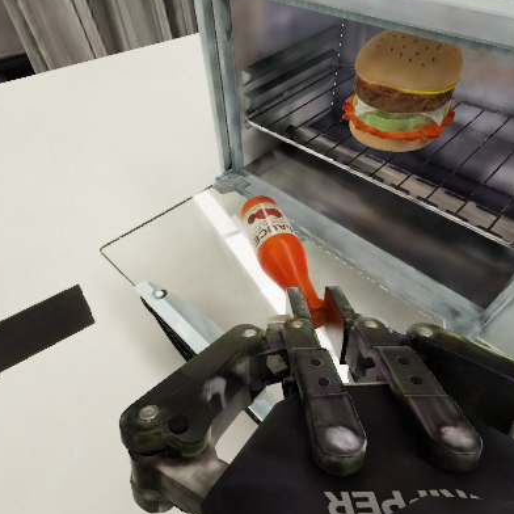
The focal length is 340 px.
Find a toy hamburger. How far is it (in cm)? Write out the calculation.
Pixel: (420, 105)
Edges: (354, 82), (450, 105)
Apparent span = √((450 - 354)² + (105 - 82)²) = 99 px
Real span ≈ 6.8 cm
Distance = focal length × real span / apparent span = 340 × 6.8 / 99 = 23.4 cm
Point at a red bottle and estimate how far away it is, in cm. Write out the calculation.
Pixel: (278, 256)
Edges: (264, 273), (305, 253)
Apparent span = √((305 - 264)² + (273 - 253)²) = 46 px
Real span ≈ 2.6 cm
Distance = focal length × real span / apparent span = 340 × 2.6 / 46 = 19.2 cm
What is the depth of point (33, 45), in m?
1.433
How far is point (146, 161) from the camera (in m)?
0.419
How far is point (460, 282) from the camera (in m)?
0.255
